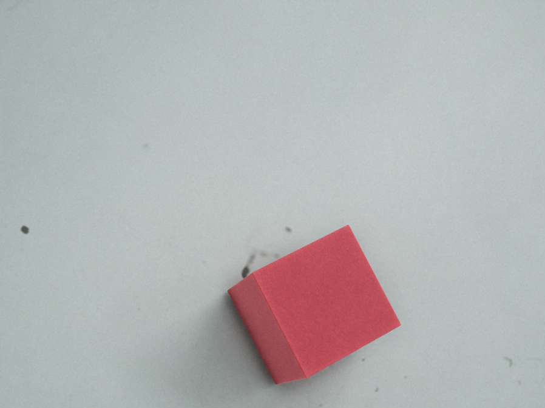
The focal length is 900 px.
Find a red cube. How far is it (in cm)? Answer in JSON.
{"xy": [331, 294], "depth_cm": 38.8}
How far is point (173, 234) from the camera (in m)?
0.425
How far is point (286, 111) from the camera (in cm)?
45.6
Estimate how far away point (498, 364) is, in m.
0.461
